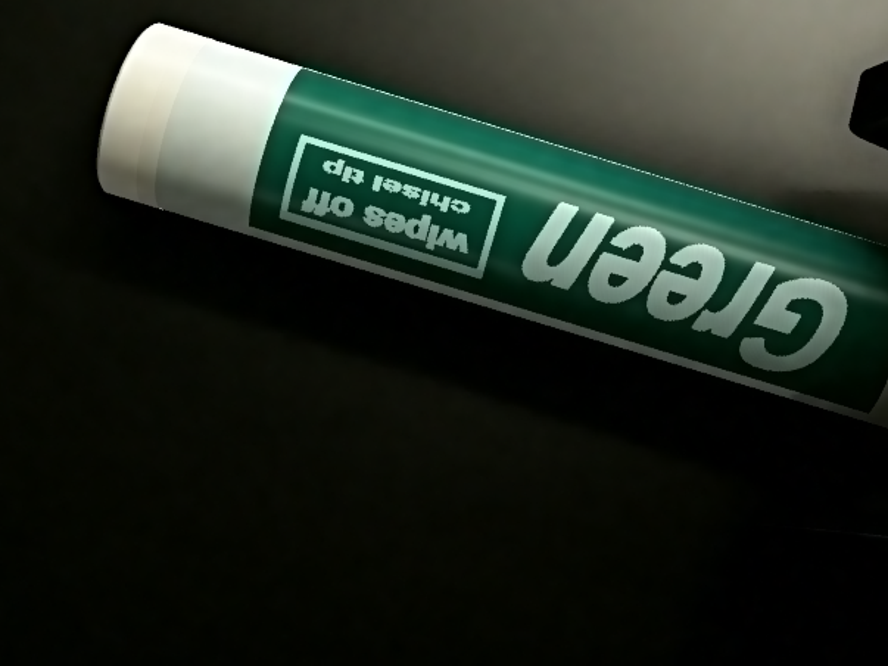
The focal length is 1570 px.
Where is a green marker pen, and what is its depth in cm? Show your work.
Location: (834, 308)
Endpoints: (542, 324), (593, 156)
Size in the image = sqrt((593 - 542)^2 + (324 - 156)^2) = 176 px
Physical size ≈ 1.8 cm
Depth = focal length * physical size / size in the image = 1570 * 1.8 / 176 = 16.1 cm
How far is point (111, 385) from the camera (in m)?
0.165
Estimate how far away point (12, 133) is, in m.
0.174
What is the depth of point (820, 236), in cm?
15.5
